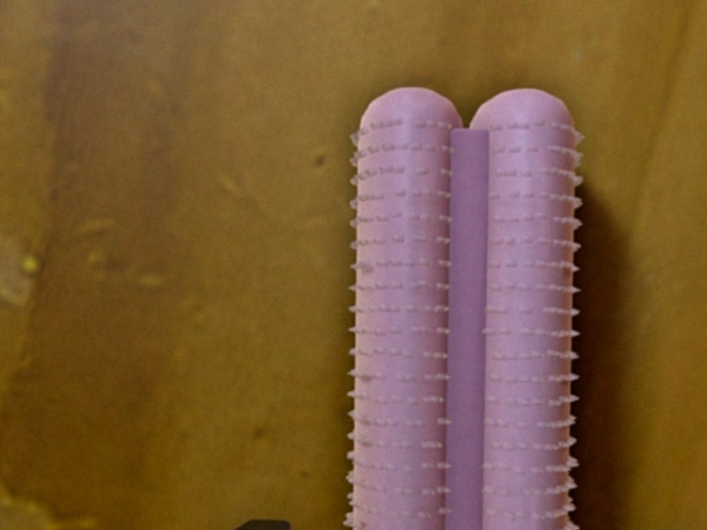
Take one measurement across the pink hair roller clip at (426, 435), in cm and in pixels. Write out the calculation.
Real size: about 2.5 cm
Edge pixels: (347, 434), (574, 438)
Size in pixels = sqrt((574 - 347)^2 + (438 - 434)^2) = 227 px
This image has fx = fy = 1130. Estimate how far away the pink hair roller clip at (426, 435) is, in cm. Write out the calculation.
Depth = focal length * real size / size in pixels = 1130 * 2.5 / 227 = 12.4 cm
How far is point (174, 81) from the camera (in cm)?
14.0
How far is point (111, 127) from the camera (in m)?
0.140
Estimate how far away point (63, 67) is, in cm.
14.0
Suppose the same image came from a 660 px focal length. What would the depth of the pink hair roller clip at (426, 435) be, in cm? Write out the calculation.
Depth = focal length * real size / size in pixels = 660 * 2.5 / 227 = 7.3 cm
